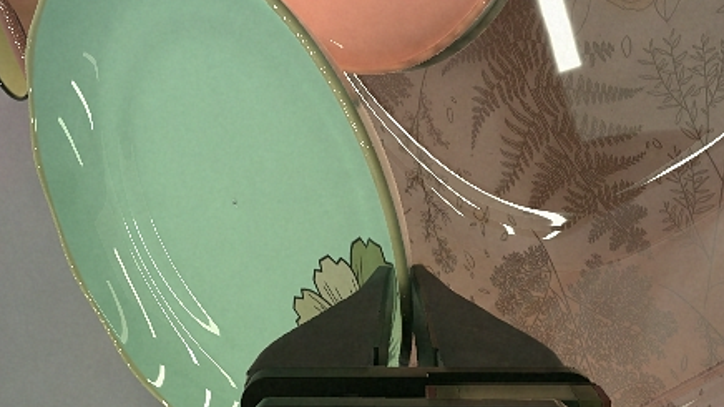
- how far the point at <269, 27> from the point at <326, 258>
a. 78 millimeters b. 38 millimeters
- a.
- The point at <130, 55> is how far from the camera?
a. 26 millimeters b. 124 millimeters c. 270 millimeters d. 56 millimeters
- c.
- Would you say the point at <269, 27> is behind the point at <226, 190>, depth-wise, from the camera's view?
a. No b. Yes
- a.
- i need the depth for the point at <527, 367>
a. 280 millimeters b. 124 millimeters c. 186 millimeters
- b.
- What depth does the camera see the point at <62, 152> at?
a. 53 millimeters b. 304 millimeters c. 95 millimeters d. 170 millimeters
- b.
- Where along the depth axis is the point at <166, 215>, counting from the camera?
a. 300 millimeters b. 1887 millimeters c. 1022 millimeters d. 553 millimeters
- a.
- If you measured straight from the point at <527, 367> to the point at <62, 152> with a ruler, what would you get?
a. 434 millimeters b. 137 millimeters c. 773 millimeters d. 243 millimeters
- d.
- Checking: how far is the point at <326, 258> from my camera right now?
a. 241 millimeters b. 455 millimeters
- a.
